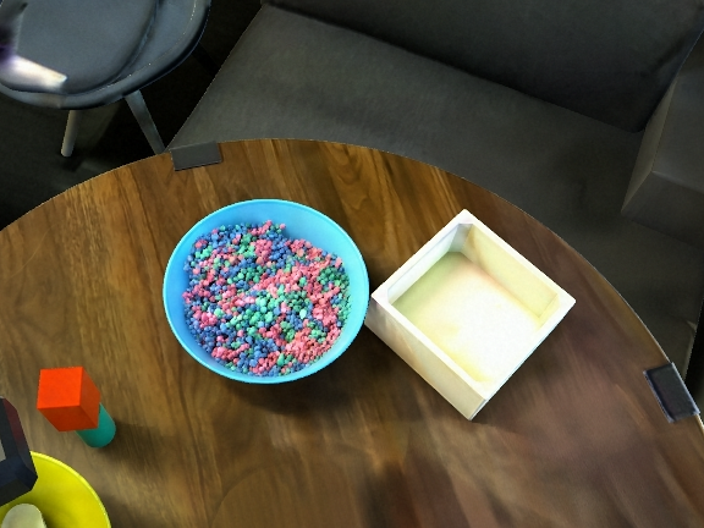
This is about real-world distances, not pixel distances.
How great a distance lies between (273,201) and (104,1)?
118.1cm

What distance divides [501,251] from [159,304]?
0.32 metres

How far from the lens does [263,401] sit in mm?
666

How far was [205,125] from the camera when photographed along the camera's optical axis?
1.60m

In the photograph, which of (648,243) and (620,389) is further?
(648,243)

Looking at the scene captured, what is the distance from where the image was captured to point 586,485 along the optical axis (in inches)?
25.91

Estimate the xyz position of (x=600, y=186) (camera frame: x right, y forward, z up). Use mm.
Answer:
(519, 1585, 162)

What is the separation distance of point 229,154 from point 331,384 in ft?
0.88

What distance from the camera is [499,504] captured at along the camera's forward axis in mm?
644

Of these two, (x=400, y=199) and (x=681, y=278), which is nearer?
(x=400, y=199)

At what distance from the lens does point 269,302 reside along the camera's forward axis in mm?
665

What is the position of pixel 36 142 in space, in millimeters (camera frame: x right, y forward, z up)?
(-841, 2023, 324)

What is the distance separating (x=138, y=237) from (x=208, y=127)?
0.91m

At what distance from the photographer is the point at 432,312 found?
28.12 inches

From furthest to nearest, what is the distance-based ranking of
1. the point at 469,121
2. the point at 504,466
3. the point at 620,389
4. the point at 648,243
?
the point at 469,121 → the point at 648,243 → the point at 620,389 → the point at 504,466

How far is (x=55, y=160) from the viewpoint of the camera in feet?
6.56

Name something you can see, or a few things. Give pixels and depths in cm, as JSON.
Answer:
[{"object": "wooden box", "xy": [452, 296], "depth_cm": 72.4}, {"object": "blue bowl", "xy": [259, 212], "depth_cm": 69.2}, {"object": "coloured gravel", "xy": [262, 303], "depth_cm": 66.3}]

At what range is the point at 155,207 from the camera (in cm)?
74.7
